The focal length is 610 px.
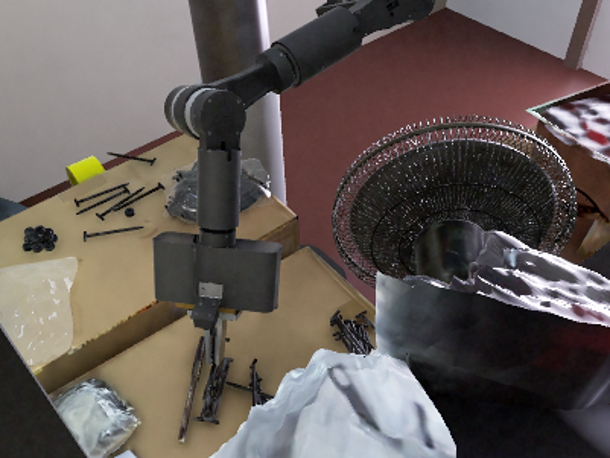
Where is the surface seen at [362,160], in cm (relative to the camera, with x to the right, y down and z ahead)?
(11.0, -13.0, 117.2)

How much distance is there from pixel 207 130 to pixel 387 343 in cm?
35.1

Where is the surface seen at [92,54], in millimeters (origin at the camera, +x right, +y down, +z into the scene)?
(-776, -636, 2245)

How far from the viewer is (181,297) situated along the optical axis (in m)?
0.709

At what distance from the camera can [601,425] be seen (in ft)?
1.332

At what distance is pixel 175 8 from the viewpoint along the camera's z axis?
2.363m

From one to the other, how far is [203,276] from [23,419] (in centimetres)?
51.2

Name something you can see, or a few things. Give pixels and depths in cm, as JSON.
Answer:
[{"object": "empty clear plastic bag", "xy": [26, 288], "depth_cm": 80.8}, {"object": "black fan", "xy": [419, 178], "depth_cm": 115.9}]

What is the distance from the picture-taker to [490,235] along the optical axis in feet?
1.417

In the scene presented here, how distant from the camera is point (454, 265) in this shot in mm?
1091

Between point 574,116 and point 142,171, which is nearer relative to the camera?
point 142,171

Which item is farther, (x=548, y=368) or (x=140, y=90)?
(x=140, y=90)

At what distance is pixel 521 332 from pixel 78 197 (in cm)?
79.5

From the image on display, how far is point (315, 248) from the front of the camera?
2097 mm

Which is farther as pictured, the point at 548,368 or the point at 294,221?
the point at 294,221

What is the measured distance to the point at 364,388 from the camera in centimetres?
36.1

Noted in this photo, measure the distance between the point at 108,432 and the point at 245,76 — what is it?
0.450 metres

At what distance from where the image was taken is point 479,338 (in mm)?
372
